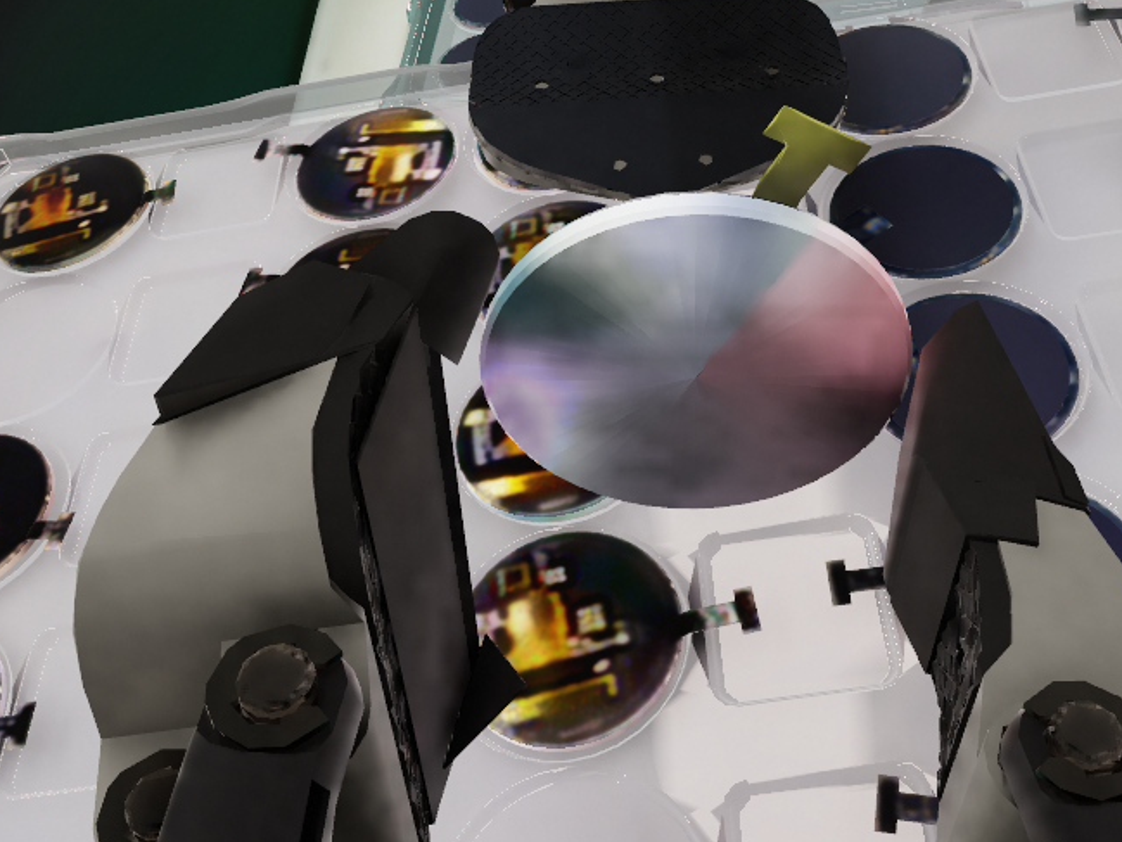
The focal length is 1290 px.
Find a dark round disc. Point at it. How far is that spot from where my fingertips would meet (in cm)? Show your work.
Where the fingertips would meet: pixel (695, 358), depth ~ 13.9 cm
Dark round disc: pixel (949, 211), depth ~ 30.9 cm
Forward = object depth - fingertip depth = 30.9 - 13.9 = 17.0 cm
Right of the fingertips ~ 6.8 cm
Down from the fingertips ~ -2.7 cm
Total distance = sqrt(forward**2 + right**2 + down**2) = sqrt(17.0**2 + 6.8**2 + (-2.7)**2) = 18.5 cm
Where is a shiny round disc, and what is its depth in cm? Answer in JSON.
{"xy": [796, 334], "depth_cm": 13.3}
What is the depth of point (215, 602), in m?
0.090
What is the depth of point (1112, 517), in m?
0.250
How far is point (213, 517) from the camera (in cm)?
8.9
